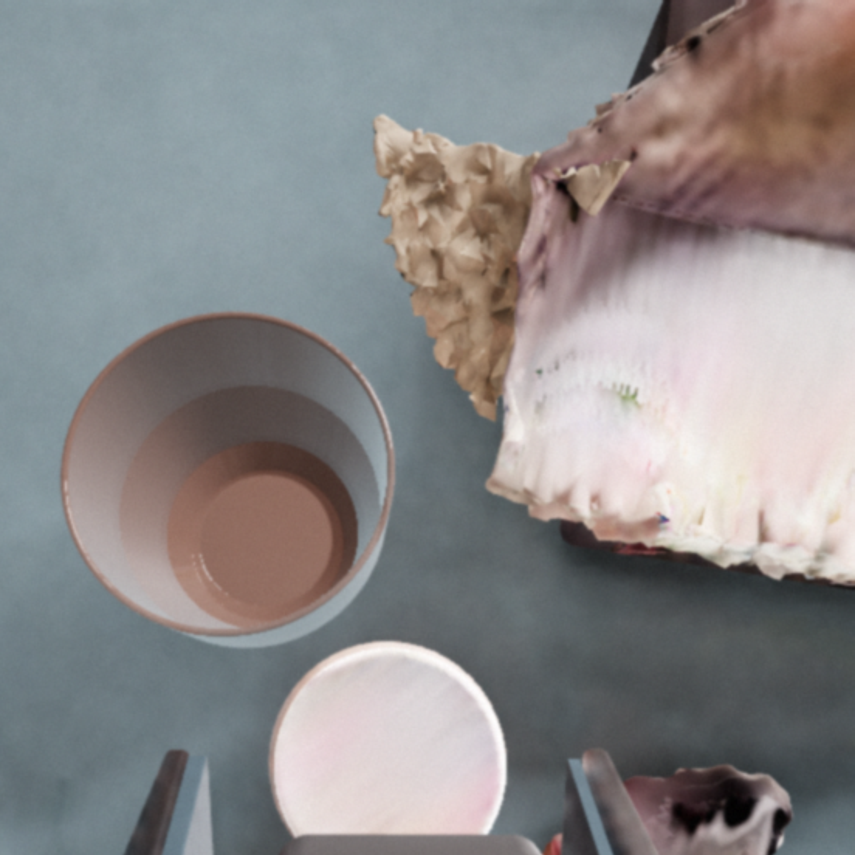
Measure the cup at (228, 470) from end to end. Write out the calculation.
Real span: about 6.7 cm
Endpoints: (191, 636), (263, 314)
Apparent span = sqrt((263 - 191)^2 + (636 - 314)^2) = 330 px
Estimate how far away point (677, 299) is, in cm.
21.1
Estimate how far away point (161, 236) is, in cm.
31.1
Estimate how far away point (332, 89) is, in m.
0.321
